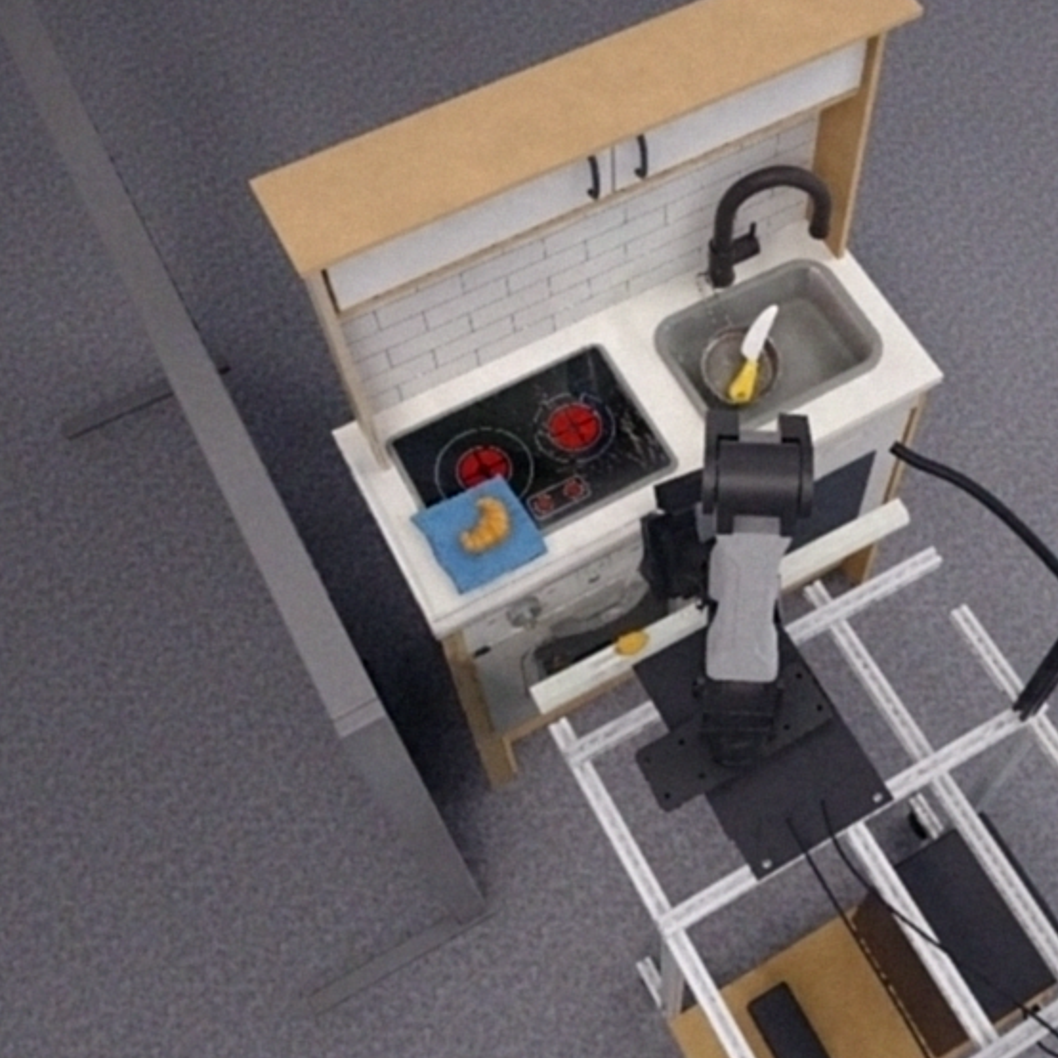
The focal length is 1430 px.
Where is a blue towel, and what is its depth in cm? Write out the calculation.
Pixel: (478, 566)
Opposite edges: (435, 557), (525, 510)
Apparent span = √((525 − 435)² + (557 − 510)²) = 102 px
Physical span ≈ 10.9 cm
Distance from the camera = focal length × physical span / apparent span = 1430 × 10.9 / 102 = 152.8 cm
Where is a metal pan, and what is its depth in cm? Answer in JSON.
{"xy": [722, 361], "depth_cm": 173.8}
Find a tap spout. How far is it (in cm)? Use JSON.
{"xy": [726, 239], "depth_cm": 166.3}
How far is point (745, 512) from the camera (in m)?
1.173
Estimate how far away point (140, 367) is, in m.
2.400
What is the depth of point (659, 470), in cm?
161.1
